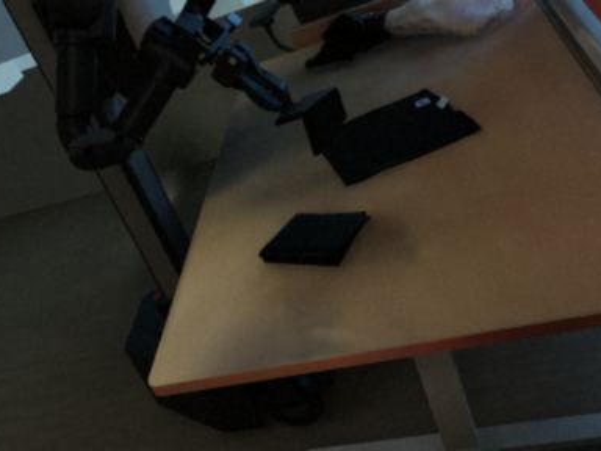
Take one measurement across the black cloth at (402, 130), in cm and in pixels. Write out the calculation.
Real size ≈ 31.0 cm
Edges: (328, 161), (454, 109)
Apparent size = √((454 - 328)² + (161 - 109)²) = 136 px
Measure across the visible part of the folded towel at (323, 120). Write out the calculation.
Real size ≈ 10.8 cm
Edges: (298, 100), (339, 133)
Apparent size = √((339 - 298)² + (133 - 100)²) = 53 px
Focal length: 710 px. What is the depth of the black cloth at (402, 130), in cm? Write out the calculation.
Distance = focal length × real size / apparent size = 710 × 31.0 / 136 = 161.8 cm
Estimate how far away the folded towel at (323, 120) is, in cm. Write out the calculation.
Distance = focal length × real size / apparent size = 710 × 10.8 / 53 = 144.7 cm
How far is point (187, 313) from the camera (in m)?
1.406
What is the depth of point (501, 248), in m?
1.199
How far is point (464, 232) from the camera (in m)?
1.273
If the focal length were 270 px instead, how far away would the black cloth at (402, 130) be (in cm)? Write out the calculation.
Distance = focal length × real size / apparent size = 270 × 31.0 / 136 = 61.5 cm
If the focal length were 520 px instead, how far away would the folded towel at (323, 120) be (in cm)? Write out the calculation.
Distance = focal length × real size / apparent size = 520 × 10.8 / 53 = 106.0 cm
